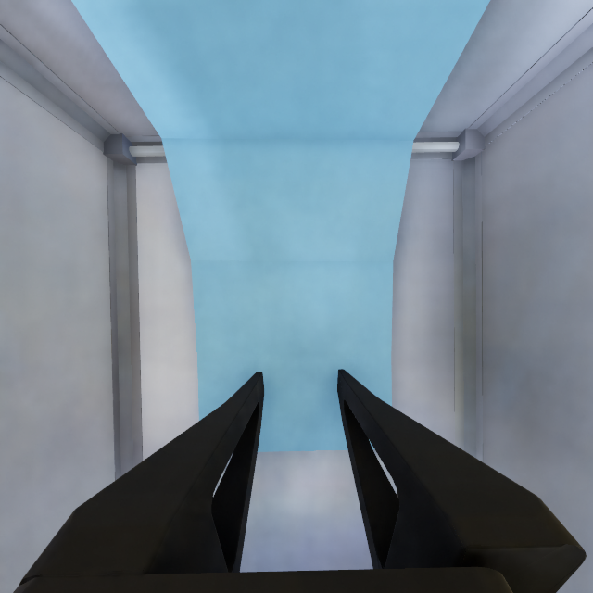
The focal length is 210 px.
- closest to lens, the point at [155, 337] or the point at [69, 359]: the point at [69, 359]
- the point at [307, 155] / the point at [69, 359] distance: 131 mm
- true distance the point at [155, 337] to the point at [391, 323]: 128 mm
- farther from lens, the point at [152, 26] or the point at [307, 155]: the point at [307, 155]
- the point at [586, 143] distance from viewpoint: 68 mm
